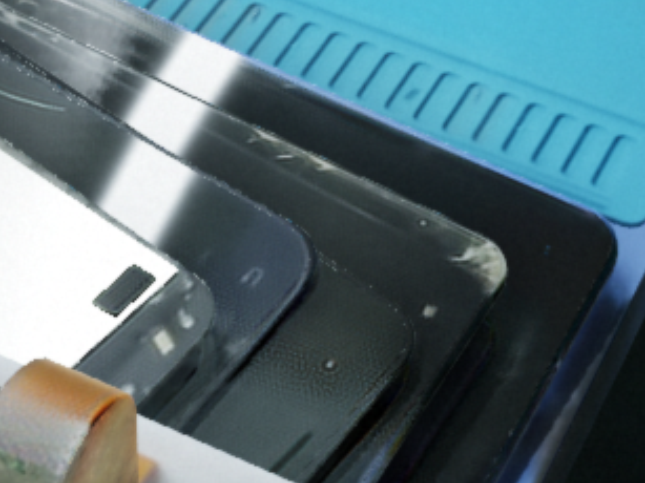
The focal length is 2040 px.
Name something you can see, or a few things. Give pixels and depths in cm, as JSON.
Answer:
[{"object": "black rounded slab", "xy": [299, 412], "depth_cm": 33.4}]

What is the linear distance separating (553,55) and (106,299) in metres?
0.131

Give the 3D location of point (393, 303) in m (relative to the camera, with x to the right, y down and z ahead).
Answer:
(0.012, 0.010, 0.346)

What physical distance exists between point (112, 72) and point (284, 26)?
0.054 m

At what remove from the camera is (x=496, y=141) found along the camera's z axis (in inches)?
15.99

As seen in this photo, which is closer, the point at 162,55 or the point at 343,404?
the point at 343,404

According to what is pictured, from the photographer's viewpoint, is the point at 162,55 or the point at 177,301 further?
the point at 162,55

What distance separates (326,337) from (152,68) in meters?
0.085

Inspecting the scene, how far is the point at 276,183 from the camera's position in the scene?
0.368 meters

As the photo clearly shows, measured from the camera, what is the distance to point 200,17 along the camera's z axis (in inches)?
16.79

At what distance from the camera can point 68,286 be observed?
33.8 centimetres

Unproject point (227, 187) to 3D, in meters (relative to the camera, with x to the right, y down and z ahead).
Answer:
(-0.017, -0.009, 0.358)

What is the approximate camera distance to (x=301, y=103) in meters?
0.397

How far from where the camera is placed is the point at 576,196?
397 millimetres

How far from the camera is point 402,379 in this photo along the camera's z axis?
0.344 m

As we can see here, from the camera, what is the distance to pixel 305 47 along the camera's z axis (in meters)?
0.422

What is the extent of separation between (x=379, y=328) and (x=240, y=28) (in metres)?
0.104
